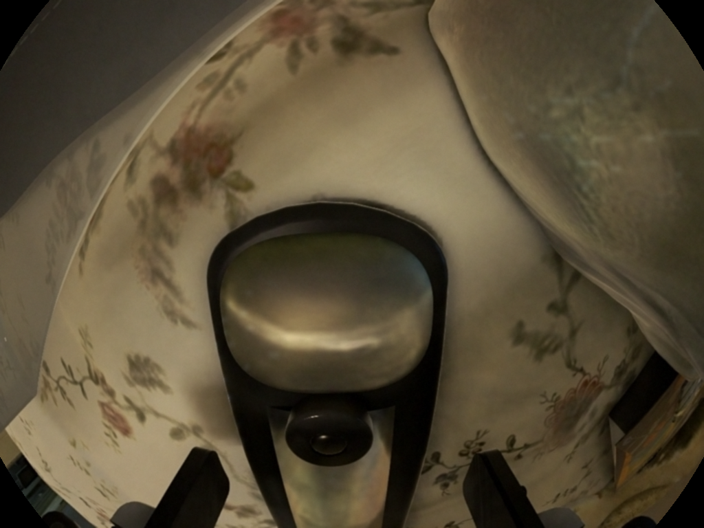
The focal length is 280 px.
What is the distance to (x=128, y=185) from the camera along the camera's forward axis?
2.60 inches

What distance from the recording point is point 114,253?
0.067m

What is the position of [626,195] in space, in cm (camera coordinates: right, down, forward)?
(3.2, -0.8, 2.0)

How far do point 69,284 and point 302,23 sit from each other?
131mm

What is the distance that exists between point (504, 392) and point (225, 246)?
95mm

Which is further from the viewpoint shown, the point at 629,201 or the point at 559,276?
the point at 559,276

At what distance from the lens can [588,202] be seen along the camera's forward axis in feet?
0.089

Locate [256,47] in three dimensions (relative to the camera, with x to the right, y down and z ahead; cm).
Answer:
(-2.9, -6.5, 6.2)

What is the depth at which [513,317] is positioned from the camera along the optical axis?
0.243 feet

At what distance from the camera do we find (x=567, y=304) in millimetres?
74

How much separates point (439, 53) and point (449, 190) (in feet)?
0.147

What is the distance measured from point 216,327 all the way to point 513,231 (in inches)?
3.33

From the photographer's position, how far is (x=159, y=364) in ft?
0.246

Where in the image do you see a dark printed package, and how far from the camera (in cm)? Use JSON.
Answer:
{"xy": [623, 412], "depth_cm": 7.3}

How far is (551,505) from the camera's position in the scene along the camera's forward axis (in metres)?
0.089

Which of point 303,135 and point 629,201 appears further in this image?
point 303,135

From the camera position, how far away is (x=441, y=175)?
2.72 inches

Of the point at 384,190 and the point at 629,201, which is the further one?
the point at 384,190
